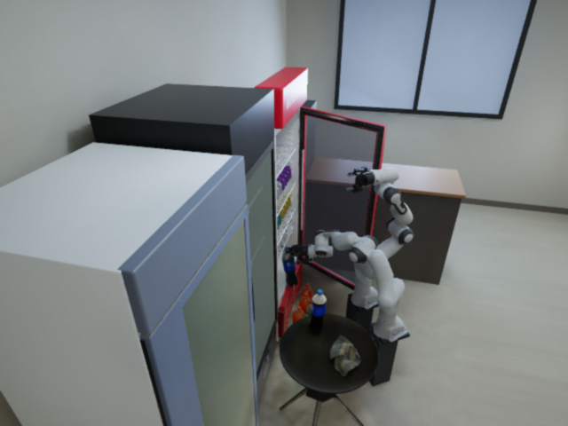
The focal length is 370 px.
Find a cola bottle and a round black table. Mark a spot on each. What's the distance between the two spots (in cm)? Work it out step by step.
Cola bottle: pixel (319, 317), depth ~ 215.5 cm
Round black table: pixel (305, 345), depth ~ 217.4 cm
Difference in the image plane ~ 18.7 cm
Depth difference = 217.4 - 215.5 = 1.9 cm
Straight-line distance = sqrt(difference in the image plane**2 + depth difference**2) = sqrt(18.7**2 + 1.9**2) = 18.8 cm
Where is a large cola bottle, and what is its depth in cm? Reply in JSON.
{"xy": [290, 270], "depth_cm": 280.9}
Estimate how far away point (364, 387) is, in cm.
264.1
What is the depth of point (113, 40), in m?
1.709
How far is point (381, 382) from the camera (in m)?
2.658
